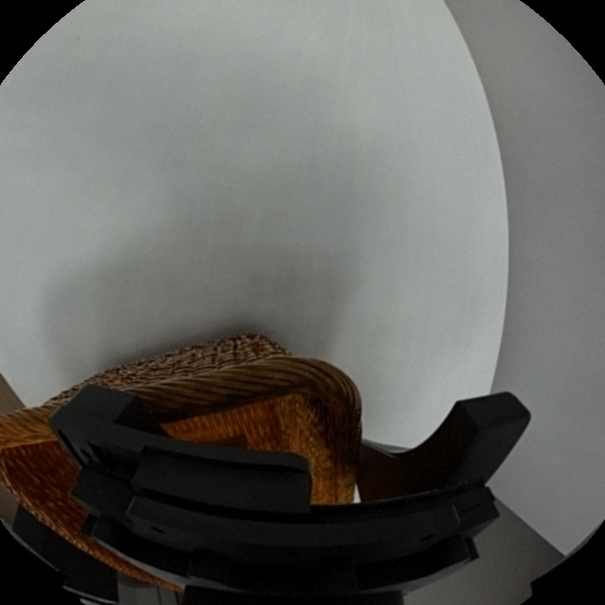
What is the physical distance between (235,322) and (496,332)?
0.409 metres

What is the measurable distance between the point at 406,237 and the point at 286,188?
0.363ft

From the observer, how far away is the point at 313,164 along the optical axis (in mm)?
153

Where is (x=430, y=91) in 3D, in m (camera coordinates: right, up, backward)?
(0.123, 0.203, -0.165)

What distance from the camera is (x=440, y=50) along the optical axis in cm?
15.3

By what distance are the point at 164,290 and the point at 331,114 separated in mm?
162

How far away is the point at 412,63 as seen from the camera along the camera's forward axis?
5.89 inches

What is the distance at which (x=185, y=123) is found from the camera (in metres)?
0.115

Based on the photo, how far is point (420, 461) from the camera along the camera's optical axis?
0.060 meters

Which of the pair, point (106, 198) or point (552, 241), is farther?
point (552, 241)

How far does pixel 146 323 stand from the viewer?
14.3 centimetres

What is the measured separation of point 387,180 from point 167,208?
6.22 inches

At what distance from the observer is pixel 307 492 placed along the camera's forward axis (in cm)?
3.1

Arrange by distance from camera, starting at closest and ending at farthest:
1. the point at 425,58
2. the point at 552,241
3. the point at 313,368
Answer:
the point at 313,368, the point at 425,58, the point at 552,241

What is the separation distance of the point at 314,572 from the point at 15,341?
22.4 centimetres

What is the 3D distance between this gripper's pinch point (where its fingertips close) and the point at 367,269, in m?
0.134

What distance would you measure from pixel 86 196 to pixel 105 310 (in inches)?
2.84

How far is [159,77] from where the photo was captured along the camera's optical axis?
0.096 meters

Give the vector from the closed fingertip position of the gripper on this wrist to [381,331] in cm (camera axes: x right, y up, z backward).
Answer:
(7.3, 6.1, -7.8)

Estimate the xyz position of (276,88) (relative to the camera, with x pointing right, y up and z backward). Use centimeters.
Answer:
(-1.7, 13.9, -12.6)

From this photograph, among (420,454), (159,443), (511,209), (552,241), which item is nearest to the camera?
(159,443)

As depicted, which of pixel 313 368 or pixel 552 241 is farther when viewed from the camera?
pixel 552 241

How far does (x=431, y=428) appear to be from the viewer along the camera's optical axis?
13.55 inches

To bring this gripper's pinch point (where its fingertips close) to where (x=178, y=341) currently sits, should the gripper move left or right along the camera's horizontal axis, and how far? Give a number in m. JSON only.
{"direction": "left", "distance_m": 0.079}

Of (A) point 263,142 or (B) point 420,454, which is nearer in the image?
(B) point 420,454

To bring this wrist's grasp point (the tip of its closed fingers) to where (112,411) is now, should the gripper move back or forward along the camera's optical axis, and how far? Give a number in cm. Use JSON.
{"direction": "back", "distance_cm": 10.3}

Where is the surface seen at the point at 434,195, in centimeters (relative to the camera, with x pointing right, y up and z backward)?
(12.1, 9.9, -20.1)
